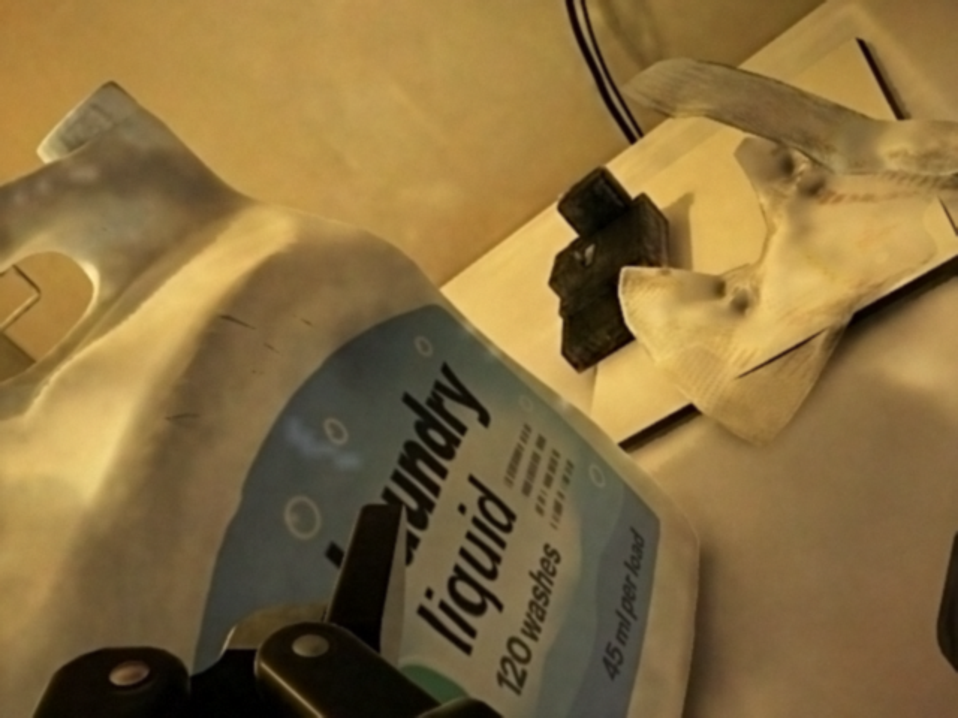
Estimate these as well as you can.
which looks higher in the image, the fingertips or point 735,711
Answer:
the fingertips
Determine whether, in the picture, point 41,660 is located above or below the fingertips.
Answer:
below
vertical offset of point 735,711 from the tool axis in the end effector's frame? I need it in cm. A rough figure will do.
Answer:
down by 11 centimetres
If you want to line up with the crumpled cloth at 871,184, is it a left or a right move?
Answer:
right
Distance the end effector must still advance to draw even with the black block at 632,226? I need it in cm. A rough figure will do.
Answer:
~41 centimetres
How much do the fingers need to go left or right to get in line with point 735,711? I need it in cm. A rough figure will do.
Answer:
right by 5 centimetres
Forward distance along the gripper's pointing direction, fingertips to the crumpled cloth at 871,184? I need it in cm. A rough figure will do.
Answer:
~30 centimetres
